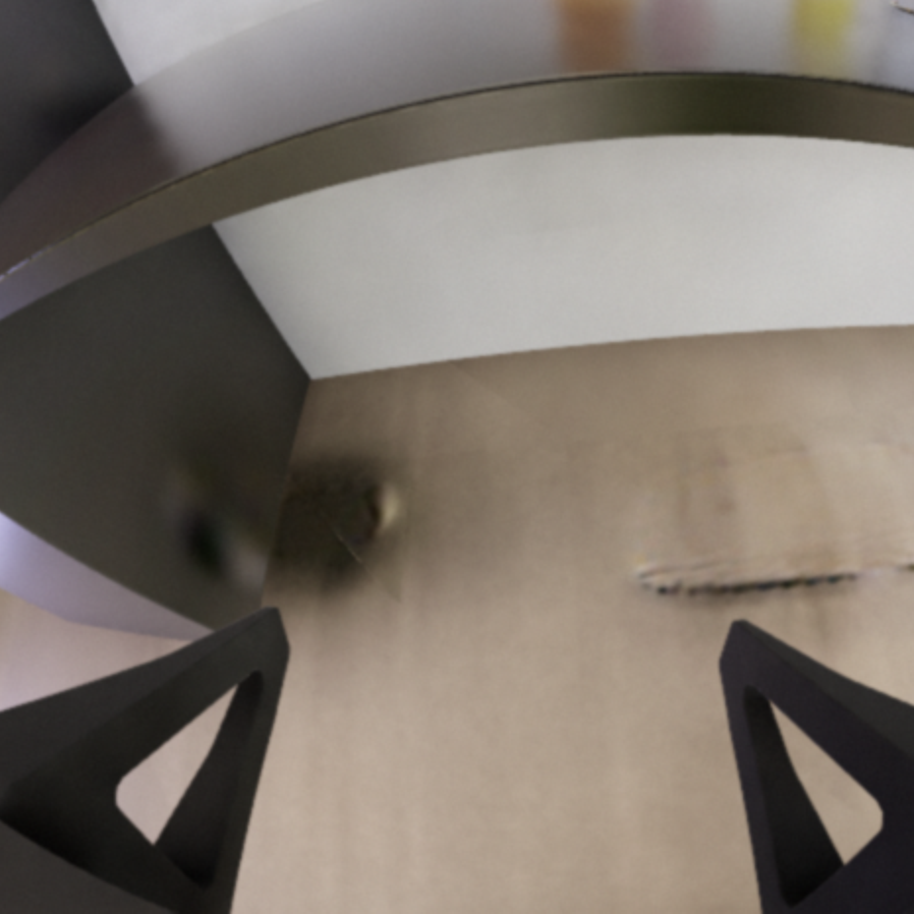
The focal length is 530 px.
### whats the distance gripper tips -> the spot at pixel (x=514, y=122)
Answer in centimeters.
14.5 centimeters

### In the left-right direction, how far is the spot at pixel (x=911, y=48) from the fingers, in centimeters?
right: 18.3 centimeters

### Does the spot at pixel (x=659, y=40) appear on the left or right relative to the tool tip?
right

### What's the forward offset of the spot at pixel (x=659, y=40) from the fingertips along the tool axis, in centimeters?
11.0 centimeters

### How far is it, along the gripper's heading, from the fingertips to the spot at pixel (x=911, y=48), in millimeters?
124 millimeters

